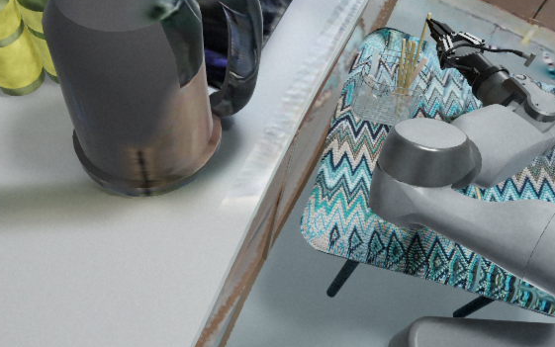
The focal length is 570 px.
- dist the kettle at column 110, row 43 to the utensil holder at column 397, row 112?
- 804 millimeters.
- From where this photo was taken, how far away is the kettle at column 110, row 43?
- 566 millimeters.
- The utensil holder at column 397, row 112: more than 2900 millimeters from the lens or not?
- No.
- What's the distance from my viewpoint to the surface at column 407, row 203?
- 637 millimeters.
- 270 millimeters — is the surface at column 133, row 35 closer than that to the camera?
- No.
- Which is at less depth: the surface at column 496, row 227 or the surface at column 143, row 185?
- The surface at column 496, row 227.
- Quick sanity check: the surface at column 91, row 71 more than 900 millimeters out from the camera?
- No.
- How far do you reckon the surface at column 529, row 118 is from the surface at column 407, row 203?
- 365 millimeters.
